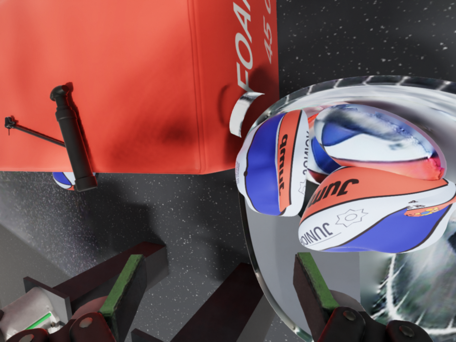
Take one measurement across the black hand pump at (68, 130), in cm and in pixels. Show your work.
Actual size ≈ 21.3 cm
Edge pixels: (55, 86), (86, 190)
Size in pixels = √((86 − 55)² + (190 − 86)²) = 109 px
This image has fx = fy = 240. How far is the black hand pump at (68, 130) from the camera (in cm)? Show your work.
Depth = focal length × actual size / size in pixels = 240 × 21.3 / 109 = 46.9 cm
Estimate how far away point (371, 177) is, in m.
0.329
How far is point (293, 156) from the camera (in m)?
0.292
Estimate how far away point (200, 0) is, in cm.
35.0
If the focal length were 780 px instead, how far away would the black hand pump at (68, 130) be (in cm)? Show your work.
Depth = focal length × actual size / size in pixels = 780 × 21.3 / 109 = 152.4 cm
